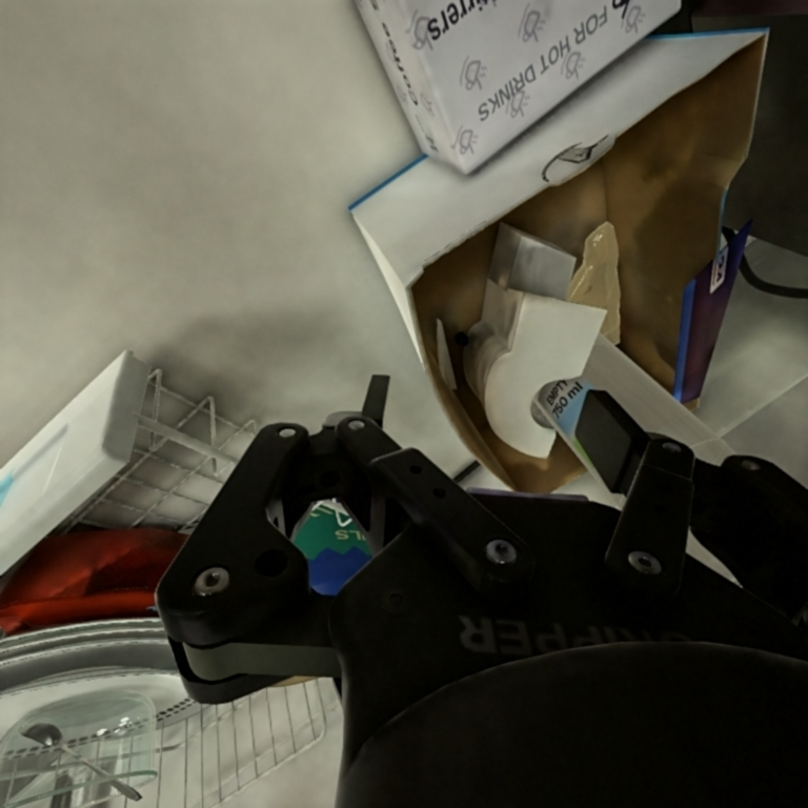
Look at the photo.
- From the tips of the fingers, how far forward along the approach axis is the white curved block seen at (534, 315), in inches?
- Still 5.2in.
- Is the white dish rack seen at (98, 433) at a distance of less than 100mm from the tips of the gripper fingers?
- No
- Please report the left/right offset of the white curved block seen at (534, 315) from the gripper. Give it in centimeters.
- 5.5cm right to line up with the white curved block seen at (534, 315).
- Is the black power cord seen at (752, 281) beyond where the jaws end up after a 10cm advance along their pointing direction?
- Yes
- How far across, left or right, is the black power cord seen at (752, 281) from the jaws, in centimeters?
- Close to 27.4cm right.
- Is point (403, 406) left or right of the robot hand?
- Left, judging by the image.
